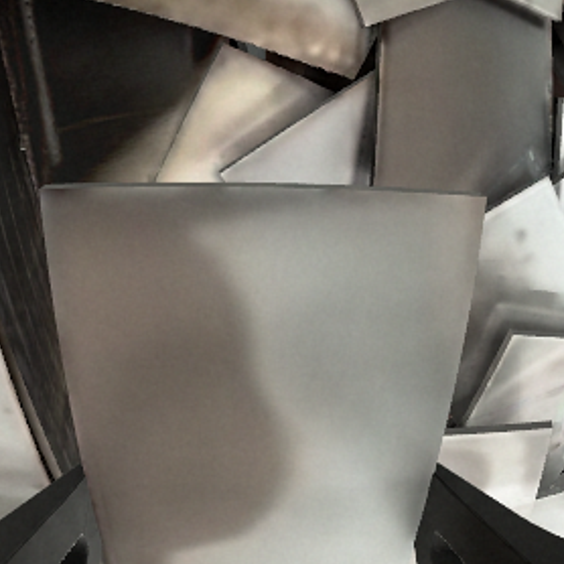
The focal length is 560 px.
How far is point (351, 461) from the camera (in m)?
0.092
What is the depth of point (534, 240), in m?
0.151
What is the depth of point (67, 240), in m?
0.076
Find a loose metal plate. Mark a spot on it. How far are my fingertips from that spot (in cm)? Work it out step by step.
Where the fingertips would meet: pixel (258, 489), depth ≈ 10.5 cm
Loose metal plate: pixel (270, 384), depth ≈ 8.6 cm
Ahead = object depth - fingertip depth = 8.6 - 10.5 = -1.9 cm
Right of the fingertips ≈ 0.1 cm
Down from the fingertips ≈ -2.4 cm
Total distance = √(ahead² + right² + down²) = √((-1.9)² + 0.1² + (-2.4)²) = 3.1 cm
